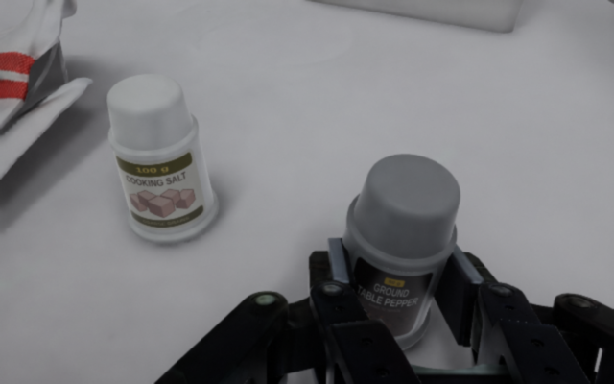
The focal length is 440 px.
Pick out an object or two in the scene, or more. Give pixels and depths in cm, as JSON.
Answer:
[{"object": "white shaker", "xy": [164, 157], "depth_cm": 17.8}]

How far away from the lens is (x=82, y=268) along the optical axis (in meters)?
0.197

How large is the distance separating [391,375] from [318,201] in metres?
0.155

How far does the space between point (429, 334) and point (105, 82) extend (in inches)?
10.75

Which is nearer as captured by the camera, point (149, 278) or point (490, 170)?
point (149, 278)

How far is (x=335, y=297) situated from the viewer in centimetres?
11.8

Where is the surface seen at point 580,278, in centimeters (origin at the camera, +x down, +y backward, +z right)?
(4.0, -20.2, 12.6)

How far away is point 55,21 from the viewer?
0.783 feet

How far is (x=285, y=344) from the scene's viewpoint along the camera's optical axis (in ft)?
0.373

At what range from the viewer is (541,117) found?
0.982ft

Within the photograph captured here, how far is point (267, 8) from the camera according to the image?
42.3 cm

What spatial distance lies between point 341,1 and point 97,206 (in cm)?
31.4

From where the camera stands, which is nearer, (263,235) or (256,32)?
(263,235)

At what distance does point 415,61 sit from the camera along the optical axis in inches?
13.88

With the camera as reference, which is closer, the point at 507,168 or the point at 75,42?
the point at 507,168

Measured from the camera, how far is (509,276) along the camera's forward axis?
20.2cm

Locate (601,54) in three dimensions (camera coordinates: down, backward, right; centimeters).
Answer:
(-11.8, -37.5, 25.1)

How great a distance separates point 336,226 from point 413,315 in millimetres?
73
